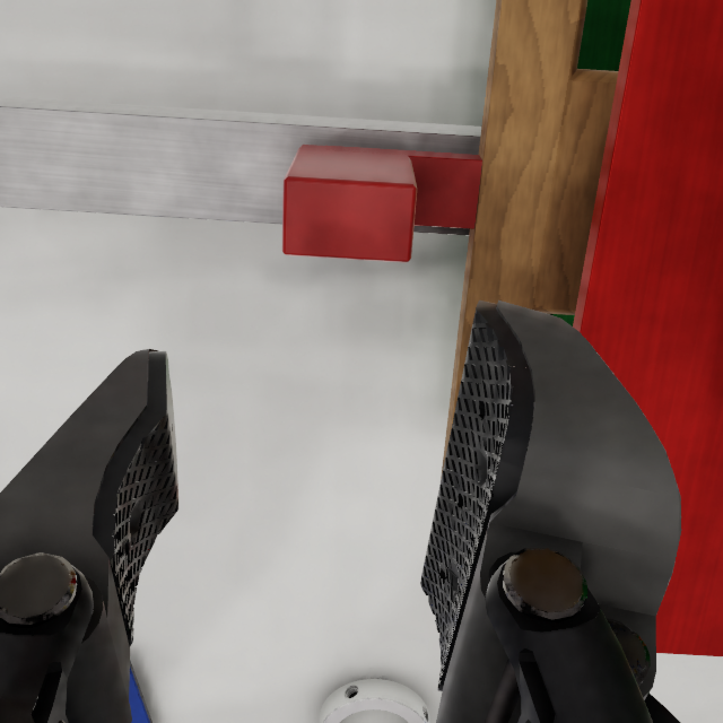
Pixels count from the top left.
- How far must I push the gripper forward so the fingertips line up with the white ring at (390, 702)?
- 2.4 in
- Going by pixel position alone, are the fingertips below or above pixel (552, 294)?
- Below
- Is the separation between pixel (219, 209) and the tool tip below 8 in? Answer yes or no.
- Yes
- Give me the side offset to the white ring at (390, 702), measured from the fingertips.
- Right: 0.7 in
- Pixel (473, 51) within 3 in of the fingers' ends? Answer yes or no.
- No
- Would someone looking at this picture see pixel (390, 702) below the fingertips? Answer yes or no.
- Yes
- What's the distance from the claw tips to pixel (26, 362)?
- 7.7 in
